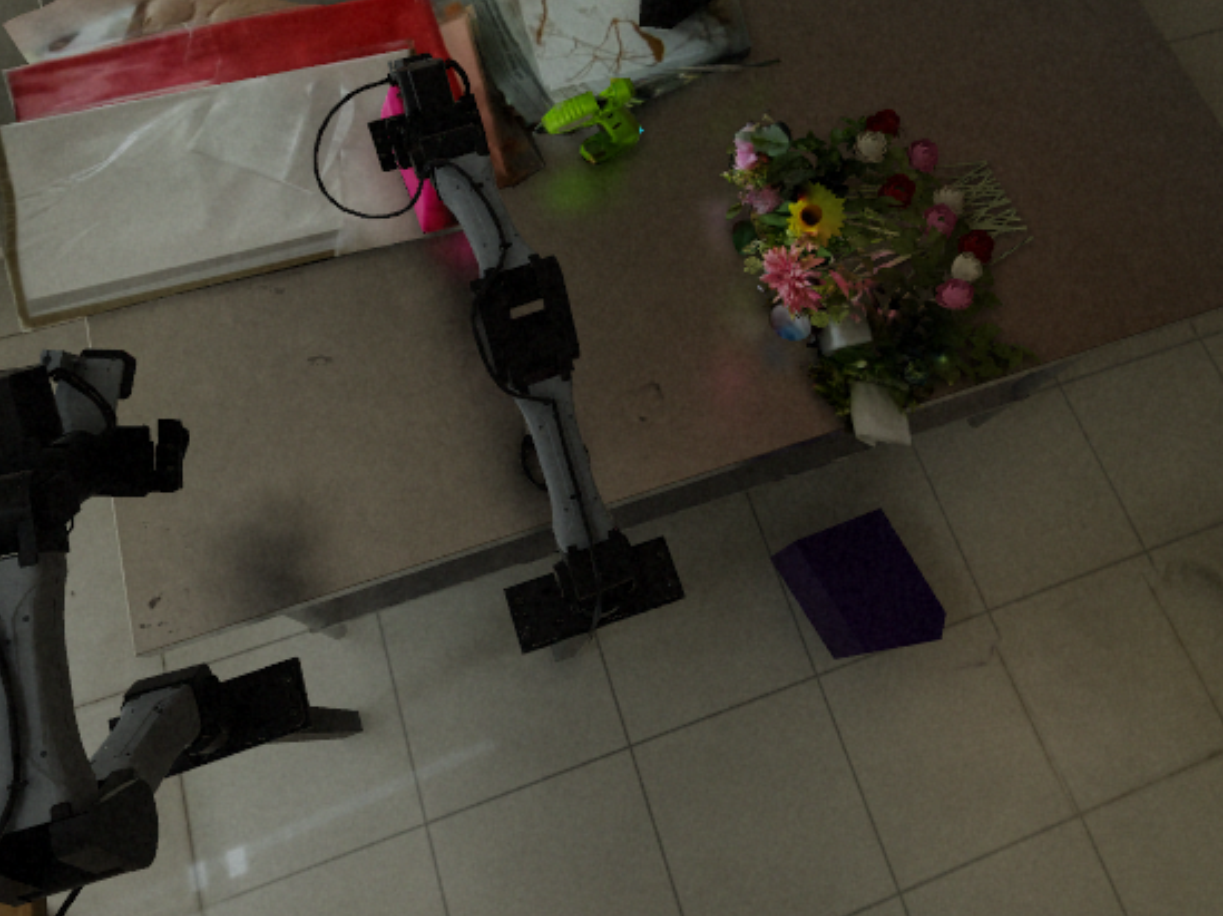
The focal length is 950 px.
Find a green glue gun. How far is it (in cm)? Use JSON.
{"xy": [613, 112], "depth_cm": 133.6}
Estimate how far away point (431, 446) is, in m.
1.224
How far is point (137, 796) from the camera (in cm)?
71.7
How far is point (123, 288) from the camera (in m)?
1.260
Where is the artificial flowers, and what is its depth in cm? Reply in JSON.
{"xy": [805, 203], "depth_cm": 122.9}
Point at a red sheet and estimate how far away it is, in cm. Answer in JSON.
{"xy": [83, 79], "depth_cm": 136.9}
